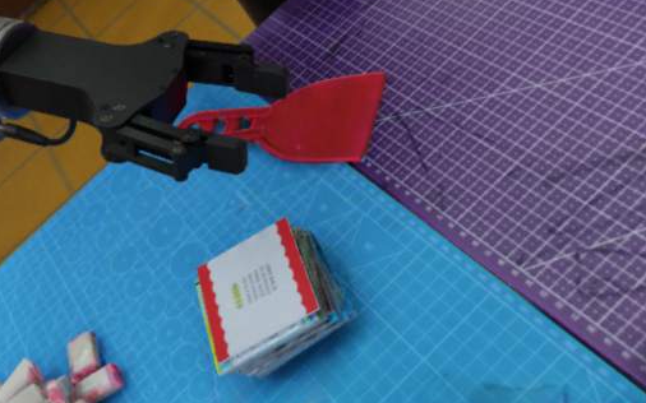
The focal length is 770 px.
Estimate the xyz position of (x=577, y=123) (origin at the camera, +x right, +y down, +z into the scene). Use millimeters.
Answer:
(145, -45, 455)

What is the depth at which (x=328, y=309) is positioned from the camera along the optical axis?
1.378 feet

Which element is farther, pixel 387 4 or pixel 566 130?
pixel 387 4

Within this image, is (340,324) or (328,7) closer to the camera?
(340,324)

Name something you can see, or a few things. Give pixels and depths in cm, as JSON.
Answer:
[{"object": "red plastic scraper", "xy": [351, 111], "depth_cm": 53.9}]

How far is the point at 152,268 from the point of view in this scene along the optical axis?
545 millimetres

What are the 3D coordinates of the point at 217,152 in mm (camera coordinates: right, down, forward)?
(-51, -24, 373)

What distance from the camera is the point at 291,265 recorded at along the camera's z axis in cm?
43.7

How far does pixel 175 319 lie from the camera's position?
0.508m

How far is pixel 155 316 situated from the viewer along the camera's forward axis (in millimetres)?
517

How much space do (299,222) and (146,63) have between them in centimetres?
15.3

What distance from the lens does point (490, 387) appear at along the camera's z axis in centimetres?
39.0

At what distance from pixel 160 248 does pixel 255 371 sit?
161 mm

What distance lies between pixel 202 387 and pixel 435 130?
0.216 metres

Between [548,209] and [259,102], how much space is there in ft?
0.821

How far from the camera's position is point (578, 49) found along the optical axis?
0.485m

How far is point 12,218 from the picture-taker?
214.8 cm

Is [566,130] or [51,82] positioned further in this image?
[566,130]
